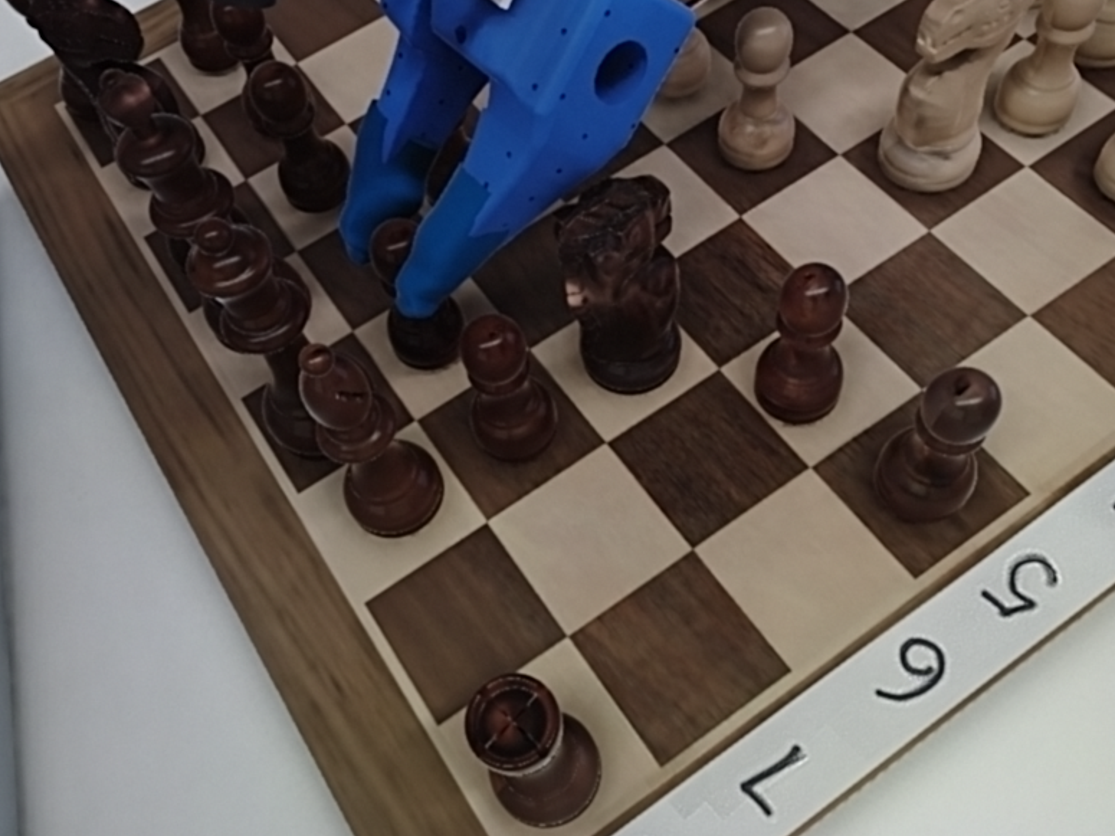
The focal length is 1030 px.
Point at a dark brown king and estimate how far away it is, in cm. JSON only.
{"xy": [180, 176], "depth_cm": 26.0}
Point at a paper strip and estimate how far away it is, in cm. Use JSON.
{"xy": [845, 714], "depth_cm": 24.4}
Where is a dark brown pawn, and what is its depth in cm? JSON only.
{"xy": [789, 370], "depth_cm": 26.9}
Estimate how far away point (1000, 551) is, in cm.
25.8
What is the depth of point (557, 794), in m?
0.23
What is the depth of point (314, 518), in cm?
28.7
